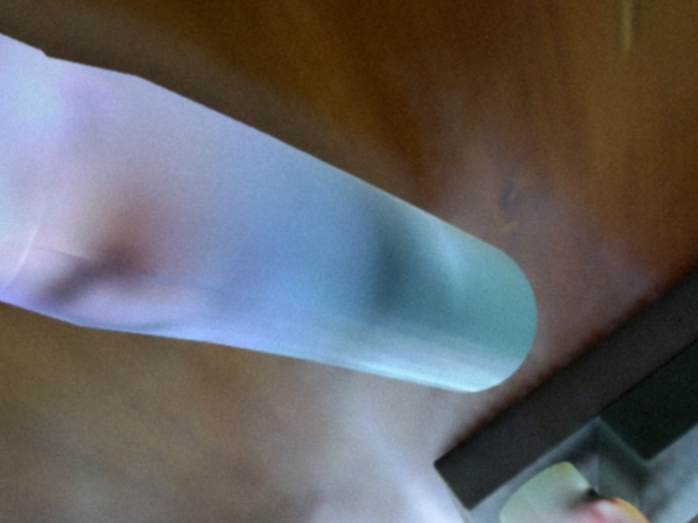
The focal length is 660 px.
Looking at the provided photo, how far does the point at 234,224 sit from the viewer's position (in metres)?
0.09

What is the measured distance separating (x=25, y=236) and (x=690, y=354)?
0.27 m

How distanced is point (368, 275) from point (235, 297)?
2.7 cm

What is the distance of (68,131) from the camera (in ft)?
0.26

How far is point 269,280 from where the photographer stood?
3.99 inches

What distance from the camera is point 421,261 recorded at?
4.99 inches

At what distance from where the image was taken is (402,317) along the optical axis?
125 mm

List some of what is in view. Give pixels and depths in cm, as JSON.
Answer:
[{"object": "book", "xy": [538, 434], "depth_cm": 27.2}]

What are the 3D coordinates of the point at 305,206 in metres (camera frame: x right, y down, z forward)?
(-0.007, -0.009, 0.106)

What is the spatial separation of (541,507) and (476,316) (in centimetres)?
16.6

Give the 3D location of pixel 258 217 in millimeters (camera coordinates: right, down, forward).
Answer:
(-13, -7, 97)

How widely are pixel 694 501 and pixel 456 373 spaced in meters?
0.27

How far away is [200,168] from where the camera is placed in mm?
90

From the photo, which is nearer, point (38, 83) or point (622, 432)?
point (38, 83)

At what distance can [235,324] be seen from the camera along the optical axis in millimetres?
104

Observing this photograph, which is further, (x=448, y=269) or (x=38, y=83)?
(x=448, y=269)

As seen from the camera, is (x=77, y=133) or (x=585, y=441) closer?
(x=77, y=133)

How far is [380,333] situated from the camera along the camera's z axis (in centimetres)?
12.4
